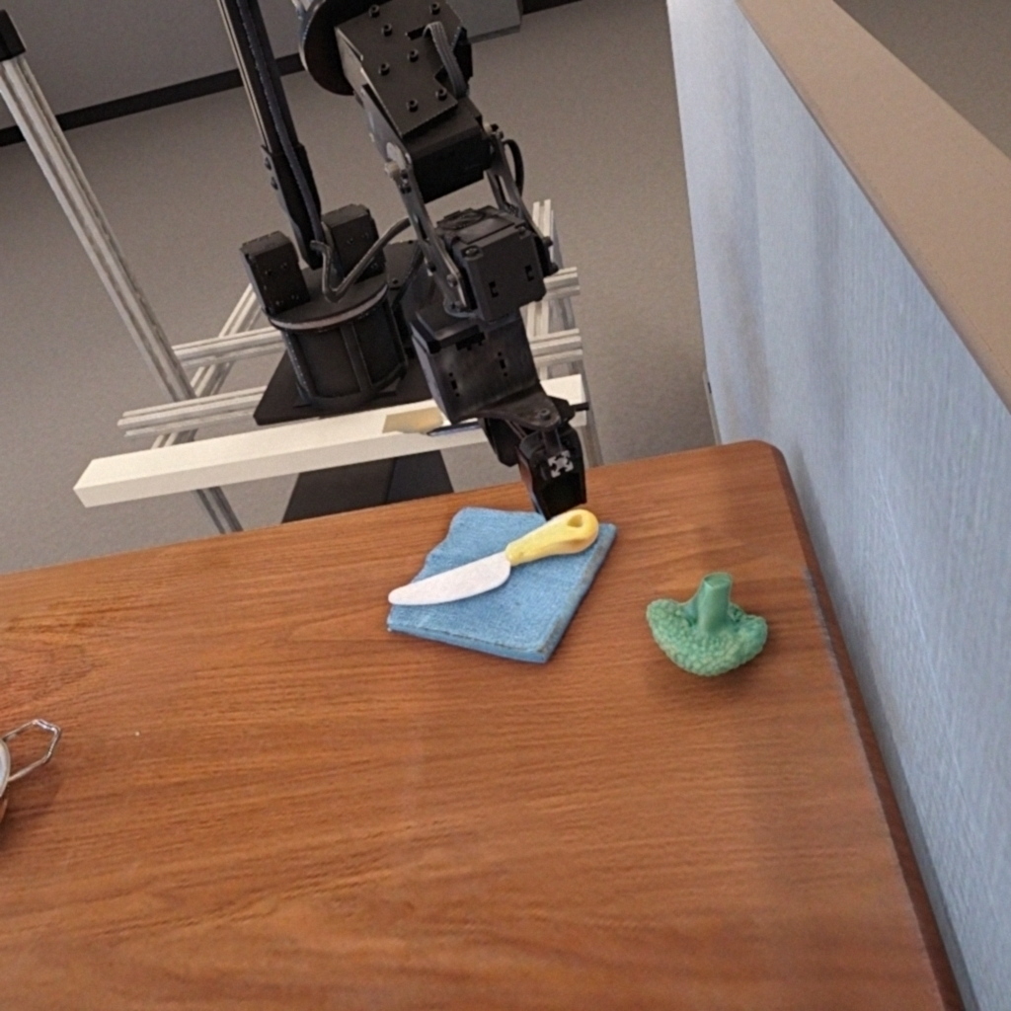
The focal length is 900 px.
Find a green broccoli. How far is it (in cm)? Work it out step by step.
Location: (711, 640)
Opposite edges: (693, 596), (729, 669)
Size in pixels = sqrt((729 - 693)^2 + (669 - 596)^2) = 81 px
Real size ≈ 3.7 cm
Depth = focal length * real size / size in pixels = 900 * 3.7 / 81 = 41.1 cm
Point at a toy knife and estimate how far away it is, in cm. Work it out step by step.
Location: (538, 542)
Opposite edges: (412, 604), (597, 521)
Size in pixels = sqrt((597 - 412)^2 + (604 - 521)^2) = 203 px
Real size ≈ 11.4 cm
Depth = focal length * real size / size in pixels = 900 * 11.4 / 203 = 50.5 cm
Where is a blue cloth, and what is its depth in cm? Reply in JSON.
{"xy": [509, 617], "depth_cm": 48.3}
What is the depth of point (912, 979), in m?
0.311
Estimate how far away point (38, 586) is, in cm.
62.5
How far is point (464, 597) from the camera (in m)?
0.504
